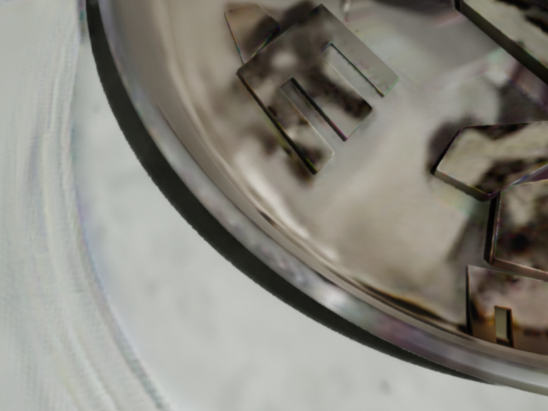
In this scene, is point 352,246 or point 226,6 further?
point 226,6

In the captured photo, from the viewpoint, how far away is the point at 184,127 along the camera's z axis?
0.18 m

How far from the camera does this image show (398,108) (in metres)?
0.20

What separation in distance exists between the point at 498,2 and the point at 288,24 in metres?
0.05

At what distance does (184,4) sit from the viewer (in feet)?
0.70

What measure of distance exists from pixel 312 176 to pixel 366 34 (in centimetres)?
4.2

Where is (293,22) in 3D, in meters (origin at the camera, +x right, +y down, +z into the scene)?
(0.005, -0.047, 0.212)

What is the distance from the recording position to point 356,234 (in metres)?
0.19

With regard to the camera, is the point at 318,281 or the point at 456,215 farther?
the point at 456,215

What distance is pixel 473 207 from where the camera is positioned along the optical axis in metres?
0.19

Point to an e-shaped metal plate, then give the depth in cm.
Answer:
(349, 115), 19.8 cm

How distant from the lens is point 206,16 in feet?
0.70

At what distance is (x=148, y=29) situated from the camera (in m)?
0.20

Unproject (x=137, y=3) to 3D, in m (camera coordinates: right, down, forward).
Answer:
(-0.032, -0.048, 0.197)

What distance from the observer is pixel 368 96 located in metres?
0.20

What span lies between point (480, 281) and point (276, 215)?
0.157ft

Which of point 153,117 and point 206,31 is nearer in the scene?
point 153,117

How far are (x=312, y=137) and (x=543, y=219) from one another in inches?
2.21
